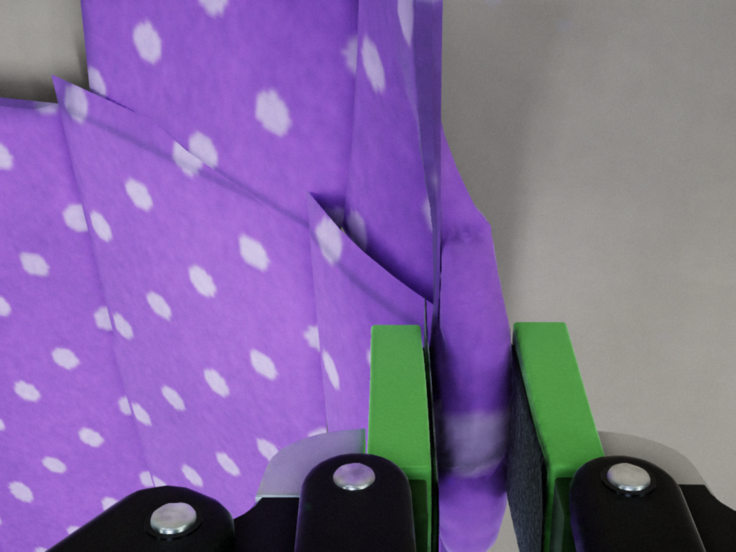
**Question:** depth of the point at [444, 471]
A) 133 millimetres B) 225 millimetres C) 78 millimetres D) 46 millimetres
**Answer:** A

**Question:** Say the depth of the point at [34, 314].
A) 156 millimetres B) 87 millimetres C) 499 millimetres D) 279 millimetres
**Answer:** D

**Question:** Say the depth of the point at [15, 65].
A) 472 millimetres B) 239 millimetres
**Answer:** B

**Question:** What is the depth value of the point at [126, 468]?
A) 319 millimetres B) 661 millimetres
**Answer:** A

**Question:** Estimate how far from the lens the point at [286, 36] is.
A) 172 millimetres B) 346 millimetres
**Answer:** A

**Question:** Along the viewing direction, how far away is the point at [21, 121]?
A) 233 millimetres B) 125 millimetres C) 66 millimetres
**Answer:** A

**Question:** The point at [543, 70] is how far from the camera?
A) 460 millimetres B) 220 millimetres
**Answer:** B

